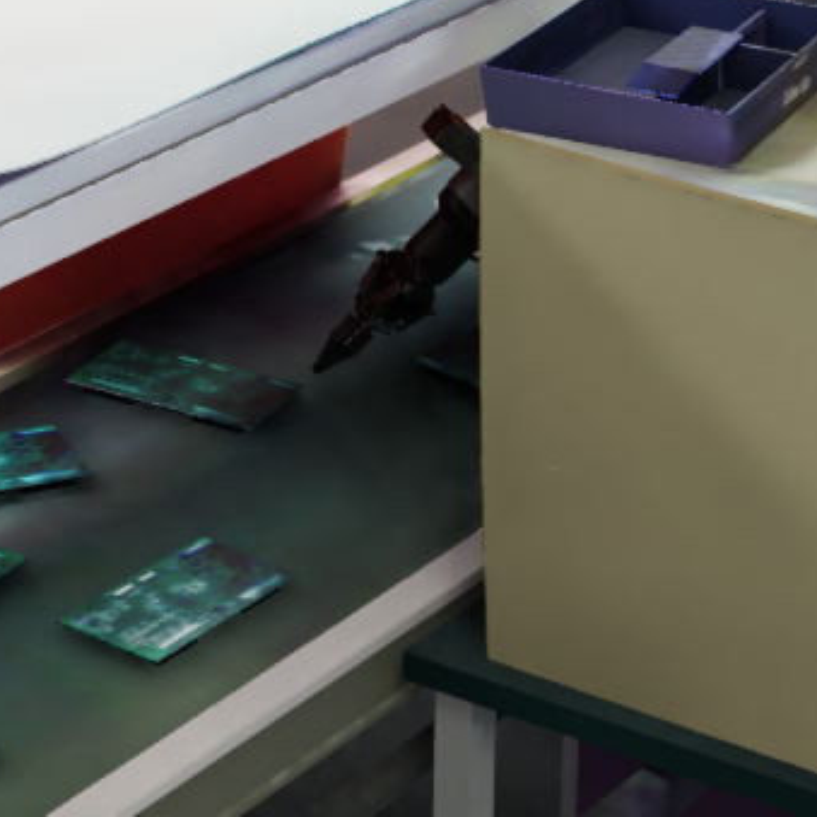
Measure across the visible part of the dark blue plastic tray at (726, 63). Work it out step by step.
Physical span: about 23.6 cm
Edges: (513, 41), (814, 95)
Span in the image = sqrt((814 - 513)^2 + (95 - 41)^2) = 306 px
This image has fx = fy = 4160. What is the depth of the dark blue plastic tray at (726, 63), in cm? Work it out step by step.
Depth = focal length * physical span / span in the image = 4160 * 23.6 / 306 = 320.8 cm
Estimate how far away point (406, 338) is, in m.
3.796
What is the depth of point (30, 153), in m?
2.847
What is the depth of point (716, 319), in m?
3.042
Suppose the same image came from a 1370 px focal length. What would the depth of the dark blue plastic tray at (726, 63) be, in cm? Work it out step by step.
Depth = focal length * physical span / span in the image = 1370 * 23.6 / 306 = 105.7 cm
